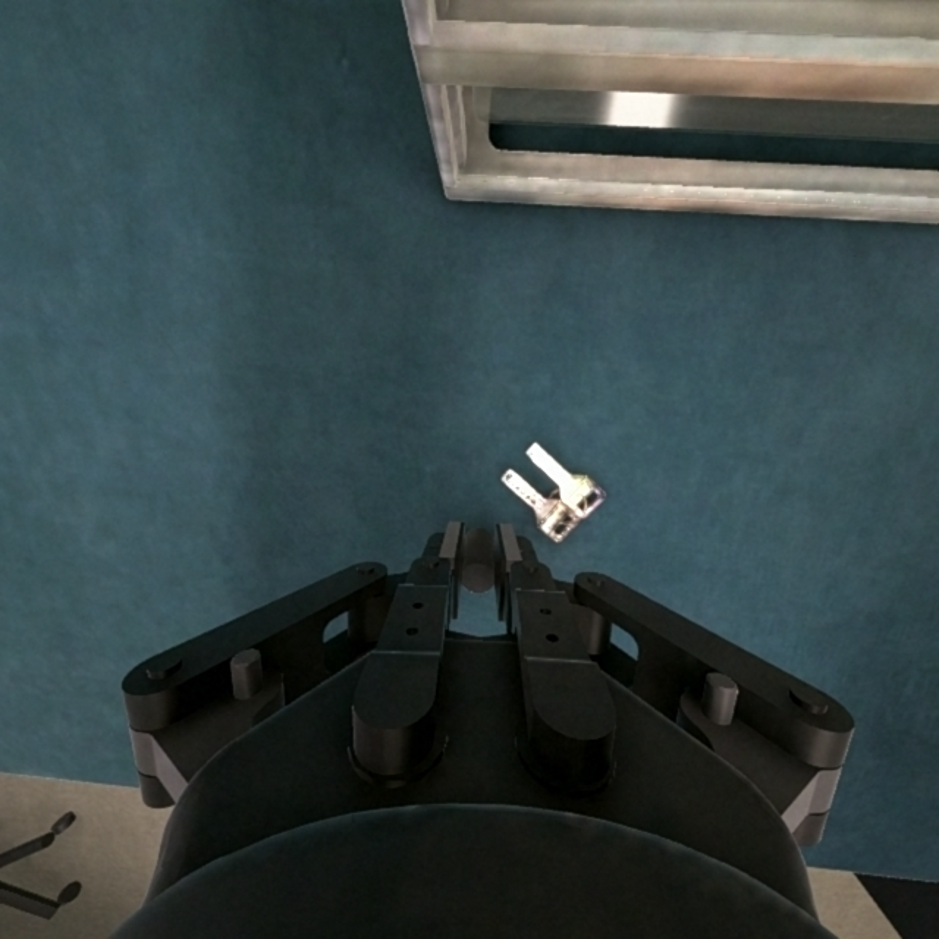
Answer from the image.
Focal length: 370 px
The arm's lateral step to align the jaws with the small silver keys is 4.6 cm to the right.
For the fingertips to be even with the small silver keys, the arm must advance 2.8 cm.
